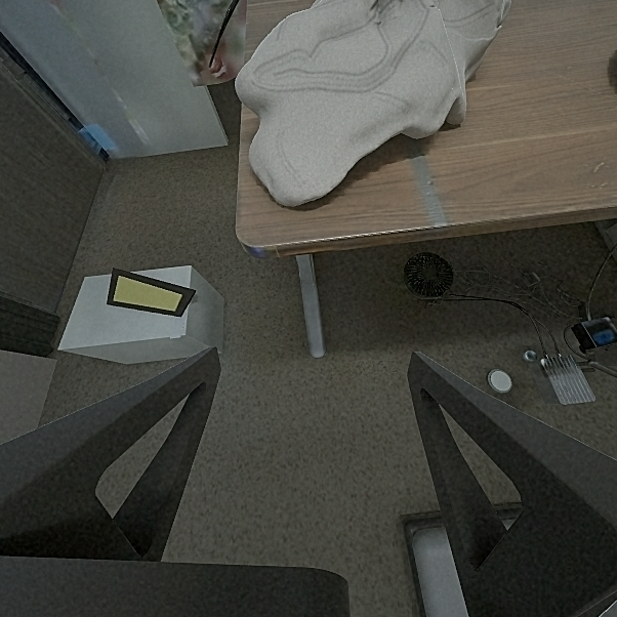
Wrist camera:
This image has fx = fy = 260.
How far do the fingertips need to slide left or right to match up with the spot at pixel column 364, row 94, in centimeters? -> 4.4 centimeters right
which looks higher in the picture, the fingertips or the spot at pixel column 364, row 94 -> the spot at pixel column 364, row 94
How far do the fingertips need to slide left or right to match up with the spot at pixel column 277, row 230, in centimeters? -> 4.6 centimeters left
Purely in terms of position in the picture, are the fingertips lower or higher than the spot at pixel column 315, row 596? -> higher
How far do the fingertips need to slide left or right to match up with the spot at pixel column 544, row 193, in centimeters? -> 24.3 centimeters right
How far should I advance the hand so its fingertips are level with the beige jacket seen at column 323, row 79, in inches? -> 9.4 inches
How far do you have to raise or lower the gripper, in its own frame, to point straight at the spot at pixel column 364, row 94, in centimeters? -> 13.2 centimeters up
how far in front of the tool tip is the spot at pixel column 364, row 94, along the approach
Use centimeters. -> 23.2 centimeters
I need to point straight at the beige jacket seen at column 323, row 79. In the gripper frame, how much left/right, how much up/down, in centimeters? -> 0.3 centimeters right / 14.6 centimeters up
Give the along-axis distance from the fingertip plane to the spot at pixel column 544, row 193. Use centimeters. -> 21.6 centimeters
